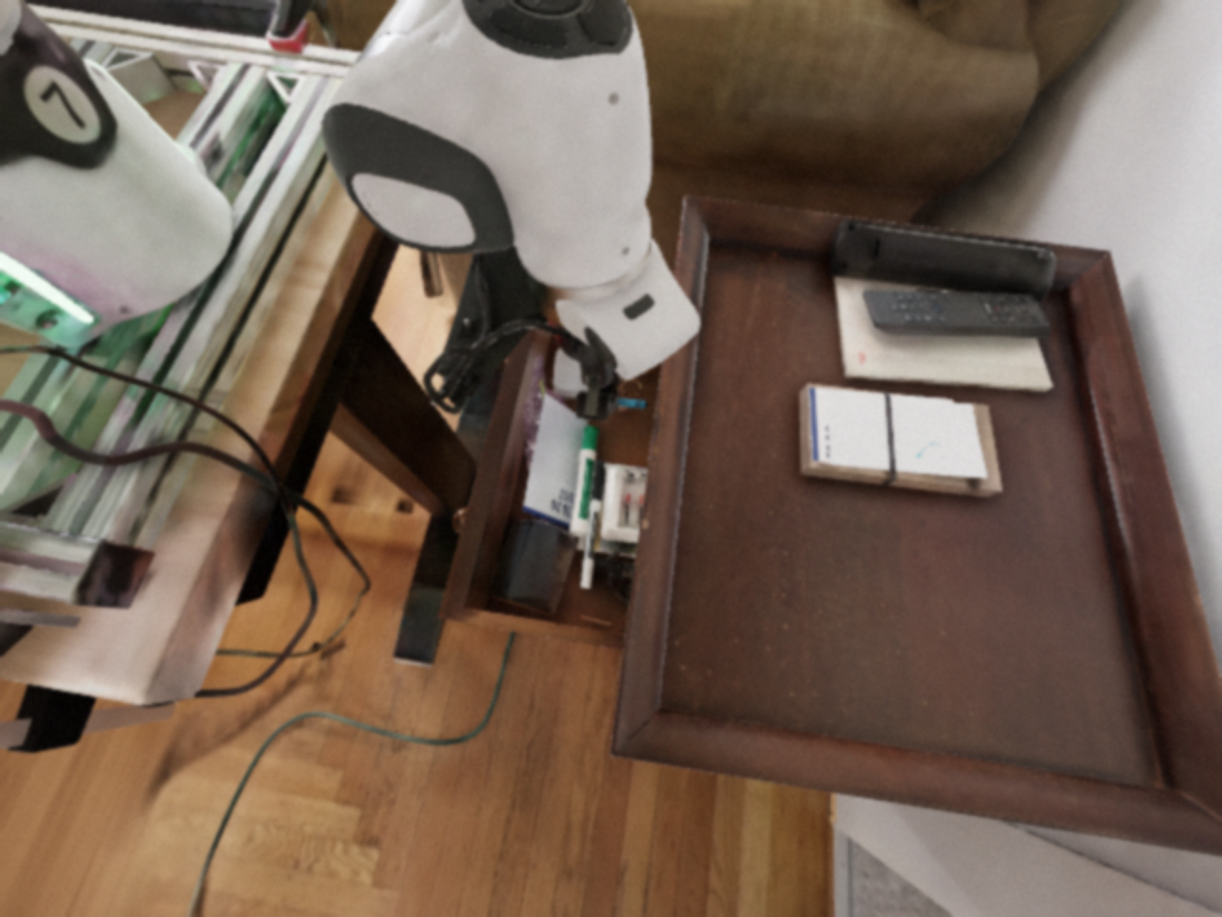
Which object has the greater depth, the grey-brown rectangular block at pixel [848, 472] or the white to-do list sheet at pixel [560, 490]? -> The white to-do list sheet.
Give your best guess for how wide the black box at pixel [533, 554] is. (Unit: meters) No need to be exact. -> ~0.07 meters.
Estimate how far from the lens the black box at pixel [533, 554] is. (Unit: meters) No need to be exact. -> ~0.47 meters.
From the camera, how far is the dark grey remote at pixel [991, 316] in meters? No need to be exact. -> ~0.46 meters.
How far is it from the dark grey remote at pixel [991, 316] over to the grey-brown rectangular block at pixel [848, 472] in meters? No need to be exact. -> ~0.22 meters.
